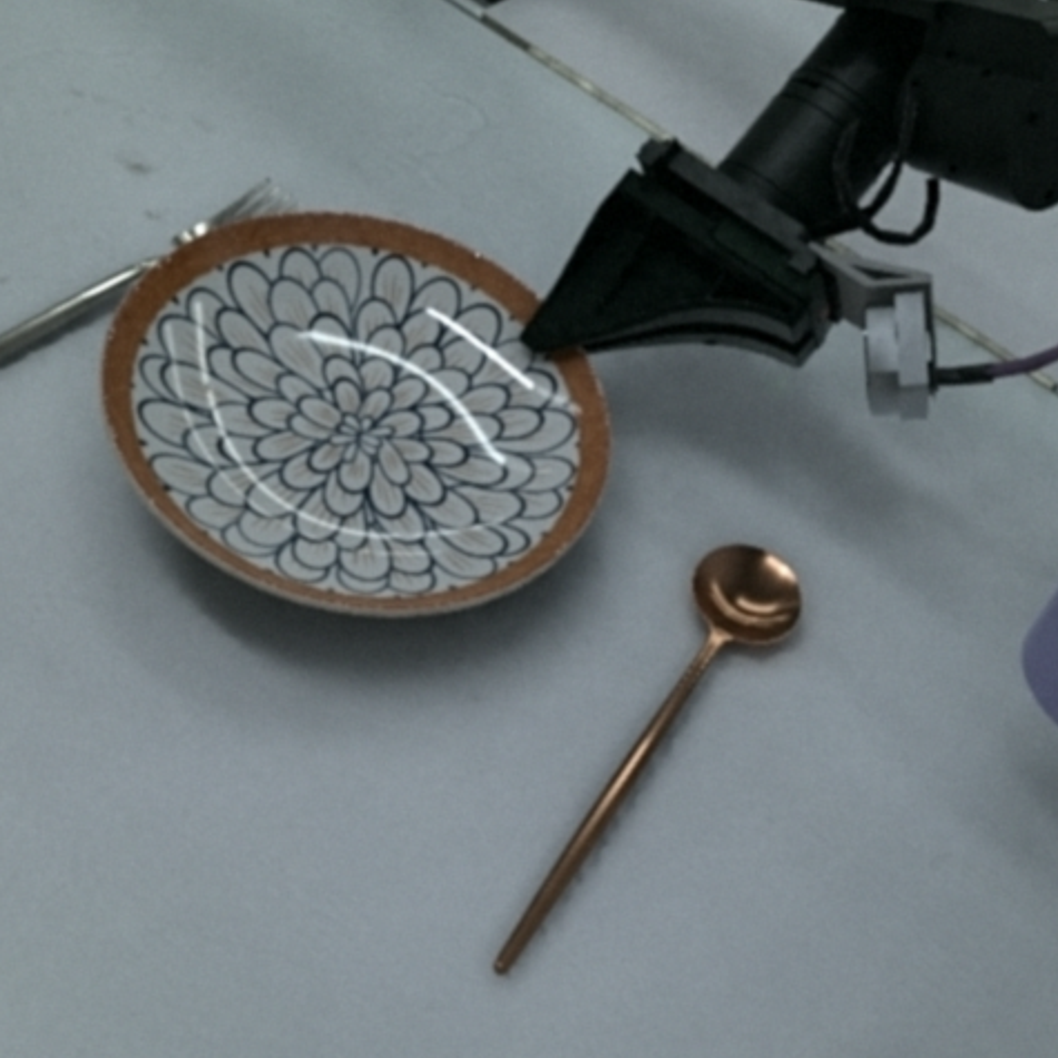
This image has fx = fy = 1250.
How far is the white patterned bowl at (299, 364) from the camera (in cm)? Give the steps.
Physical span: about 19.8 cm
Edge pixels: (107, 331), (601, 495)
Apparent span = sqrt((601 - 107)^2 + (495 - 331)^2) = 521 px
Depth = focal length * physical span / apparent span = 1250 * 19.8 / 521 = 47.5 cm
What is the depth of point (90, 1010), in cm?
37.3
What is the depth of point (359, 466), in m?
0.502
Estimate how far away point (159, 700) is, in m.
0.439
